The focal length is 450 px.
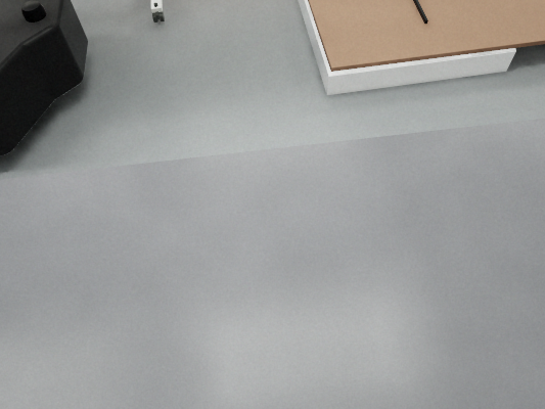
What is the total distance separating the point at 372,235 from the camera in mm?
1288

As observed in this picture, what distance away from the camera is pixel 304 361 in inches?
43.32

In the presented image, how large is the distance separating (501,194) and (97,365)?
1.20m

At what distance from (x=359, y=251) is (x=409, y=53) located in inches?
28.87

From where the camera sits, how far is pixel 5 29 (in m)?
1.39

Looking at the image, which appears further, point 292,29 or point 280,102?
point 292,29

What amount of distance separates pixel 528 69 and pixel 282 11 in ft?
3.13

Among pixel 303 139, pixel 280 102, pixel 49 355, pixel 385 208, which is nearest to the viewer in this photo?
pixel 49 355

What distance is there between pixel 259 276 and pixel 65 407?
0.56m

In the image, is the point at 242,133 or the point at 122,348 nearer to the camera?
the point at 122,348

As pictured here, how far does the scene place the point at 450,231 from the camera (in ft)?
4.23

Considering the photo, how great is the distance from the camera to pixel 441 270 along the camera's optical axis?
1223 millimetres

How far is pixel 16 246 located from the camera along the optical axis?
130.2 centimetres

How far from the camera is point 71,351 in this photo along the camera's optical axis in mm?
1128

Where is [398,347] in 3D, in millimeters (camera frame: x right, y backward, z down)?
(304, -1114, 345)

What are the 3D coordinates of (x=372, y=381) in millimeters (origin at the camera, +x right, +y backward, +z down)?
(233, -1071, 414)

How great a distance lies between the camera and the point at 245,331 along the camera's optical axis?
114.5 cm

